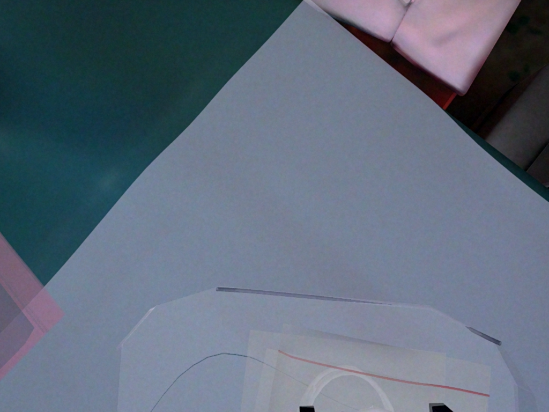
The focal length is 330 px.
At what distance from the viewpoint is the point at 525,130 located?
2.184 feet

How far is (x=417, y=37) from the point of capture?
0.547m

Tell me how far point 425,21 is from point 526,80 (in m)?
0.354

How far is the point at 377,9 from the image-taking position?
1.840ft

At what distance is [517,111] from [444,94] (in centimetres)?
20.0

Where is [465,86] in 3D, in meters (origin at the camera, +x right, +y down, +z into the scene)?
(0.306, -0.191, 0.534)

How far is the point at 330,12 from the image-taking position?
56.3 centimetres

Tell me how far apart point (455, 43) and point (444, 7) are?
0.065m

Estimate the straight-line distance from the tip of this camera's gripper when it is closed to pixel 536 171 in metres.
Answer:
0.622

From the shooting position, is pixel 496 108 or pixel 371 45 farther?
pixel 496 108

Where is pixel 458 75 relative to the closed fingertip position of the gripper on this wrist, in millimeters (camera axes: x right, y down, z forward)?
(246, -318, 371)

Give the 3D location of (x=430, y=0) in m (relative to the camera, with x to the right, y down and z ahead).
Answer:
(0.260, -0.341, 0.554)

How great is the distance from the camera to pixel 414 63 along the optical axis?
21.48 inches

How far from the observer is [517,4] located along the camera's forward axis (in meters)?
0.548

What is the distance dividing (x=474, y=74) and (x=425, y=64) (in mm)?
78

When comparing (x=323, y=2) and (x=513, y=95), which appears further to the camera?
(x=513, y=95)

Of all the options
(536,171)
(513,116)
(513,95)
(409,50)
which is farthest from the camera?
(513,95)

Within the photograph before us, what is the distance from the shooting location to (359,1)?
1.850 ft

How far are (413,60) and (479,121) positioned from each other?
1.346ft

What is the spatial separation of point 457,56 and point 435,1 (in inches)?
4.02

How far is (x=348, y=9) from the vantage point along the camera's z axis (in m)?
0.563

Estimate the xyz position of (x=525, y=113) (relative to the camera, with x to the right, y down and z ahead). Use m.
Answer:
(0.505, -0.186, 0.670)

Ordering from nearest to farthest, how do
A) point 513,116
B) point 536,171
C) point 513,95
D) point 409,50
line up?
point 409,50, point 536,171, point 513,116, point 513,95

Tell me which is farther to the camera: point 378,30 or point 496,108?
point 496,108

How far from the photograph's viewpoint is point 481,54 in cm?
53.9
